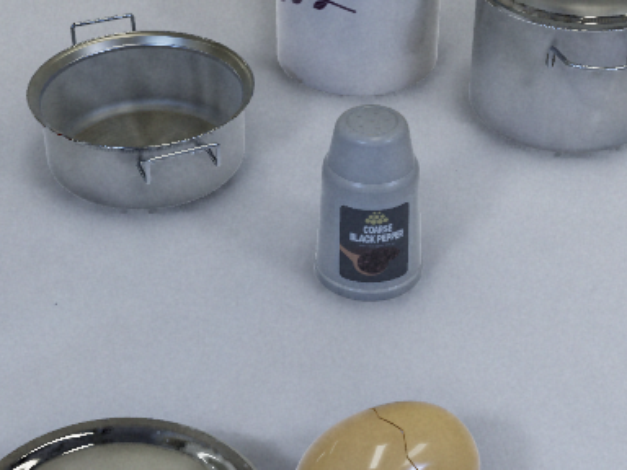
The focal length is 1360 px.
<question>So how far away from us is the open steel pot located at 178,126 in this picture (m)?</question>
<answer>0.644 metres</answer>
<question>The grey bottle located at 374,250 — depth (m)?</question>
<answer>0.529 metres</answer>
<question>How far away does pixel 57,305 sit from the point where this was shot (m)?</question>
<answer>0.541 metres</answer>
<question>Work out how far pixel 136,279 is from the camera's viewpoint. (in m)</question>
<answer>0.554 metres</answer>
<question>How far away from the viewer does pixel 288,51 sit (m)?</question>
<answer>0.672 metres</answer>
<question>Give the depth of pixel 577,128 relative to the camera. (in m)</question>
<answer>0.614 metres</answer>
<question>please estimate depth for pixel 165,116
(in m)</question>
<answer>0.651 metres</answer>
<question>Tell me how far into the scene pixel 278,190 sits, measured from the camera. (in m)</question>
<answer>0.604 metres</answer>
